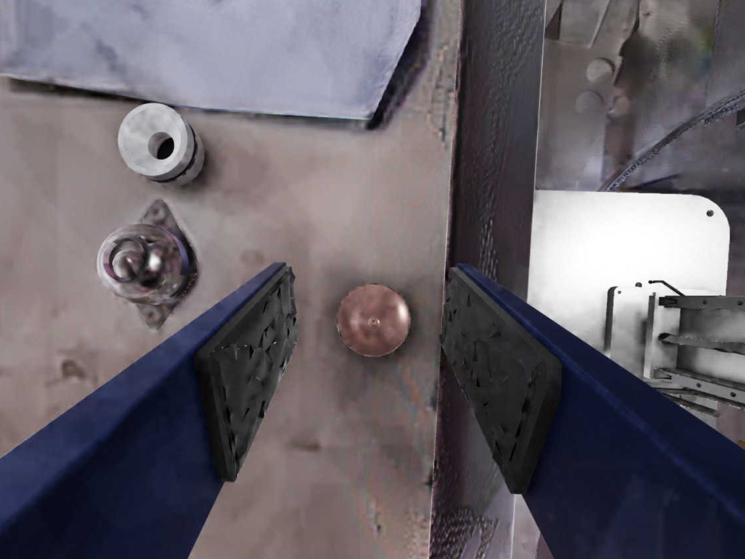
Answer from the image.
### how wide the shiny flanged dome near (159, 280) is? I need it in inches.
1.3 inches

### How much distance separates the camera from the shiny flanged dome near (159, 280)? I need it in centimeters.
10.5 centimeters

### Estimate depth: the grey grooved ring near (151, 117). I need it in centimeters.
10.3 centimeters

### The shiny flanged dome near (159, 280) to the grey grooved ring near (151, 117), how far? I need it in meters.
0.056 meters

